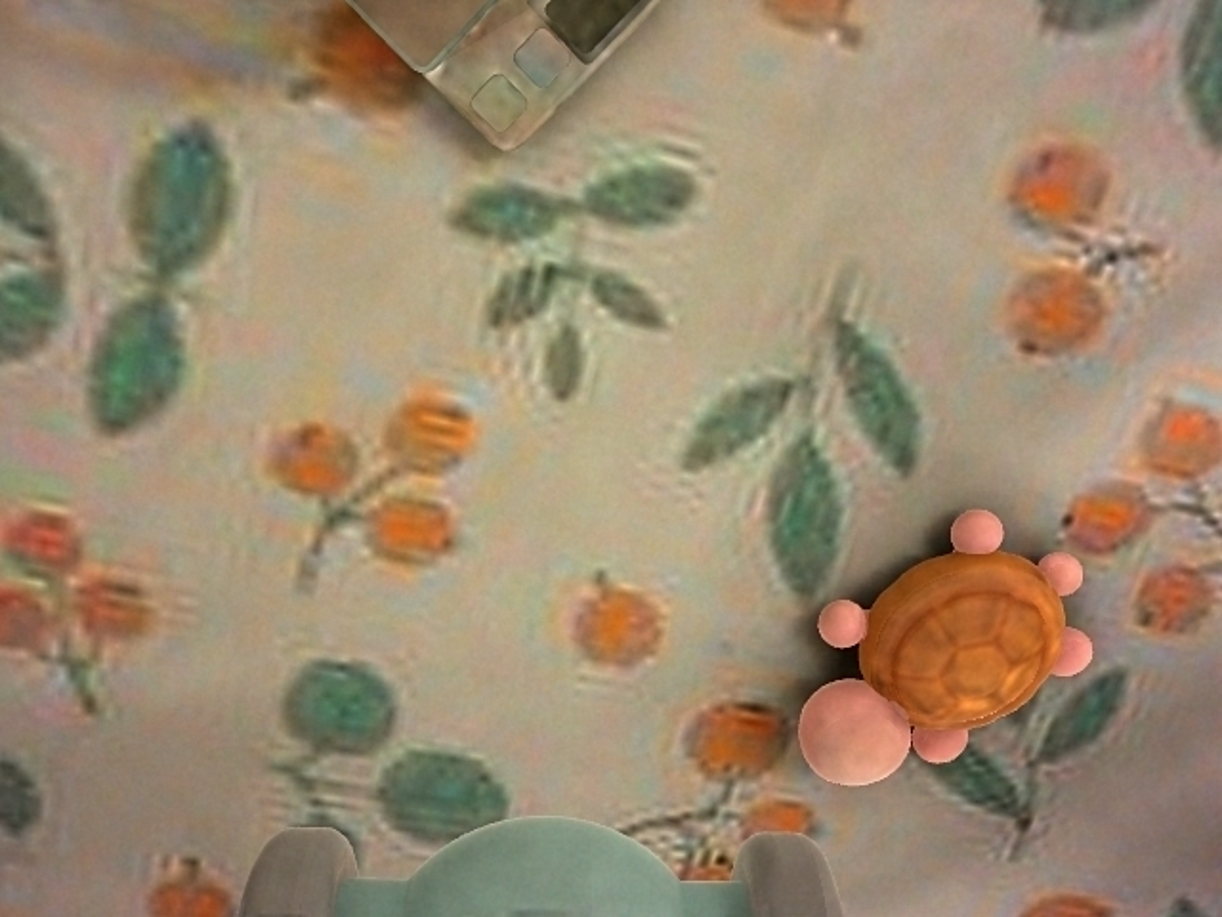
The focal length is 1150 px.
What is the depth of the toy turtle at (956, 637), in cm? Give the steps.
Real span ≈ 8.5 cm
Endpoints: (800, 744), (1073, 557)
Span in the image = sqrt((1073 - 800)^2 + (744 - 557)^2) = 331 px
Depth = focal length * real span / span in the image = 1150 * 8.5 / 331 = 29.5 cm
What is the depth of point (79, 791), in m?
0.324
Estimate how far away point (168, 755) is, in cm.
32.1
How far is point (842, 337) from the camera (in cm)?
28.6
